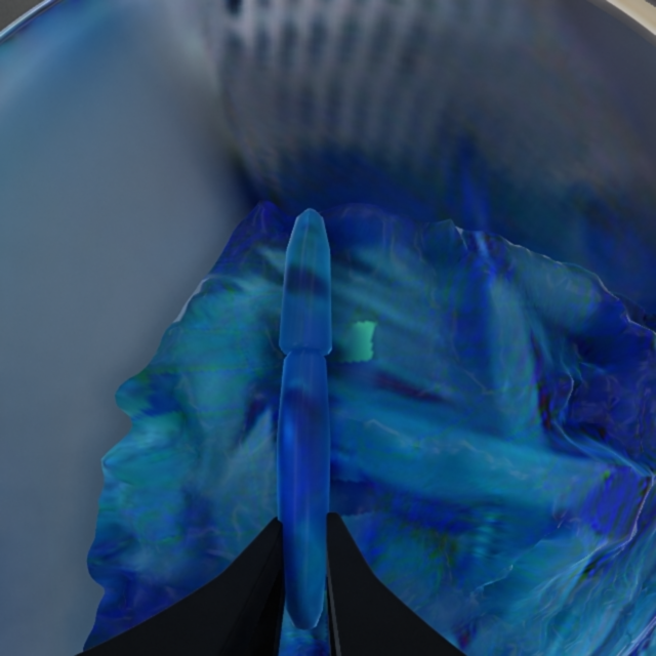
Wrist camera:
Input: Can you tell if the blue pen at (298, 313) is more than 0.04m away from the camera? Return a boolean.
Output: true
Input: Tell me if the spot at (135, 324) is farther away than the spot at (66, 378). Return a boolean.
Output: true
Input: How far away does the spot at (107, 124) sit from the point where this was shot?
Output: 0.057m
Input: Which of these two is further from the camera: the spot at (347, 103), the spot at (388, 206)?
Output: the spot at (388, 206)
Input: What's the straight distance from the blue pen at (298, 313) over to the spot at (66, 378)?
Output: 0.064m
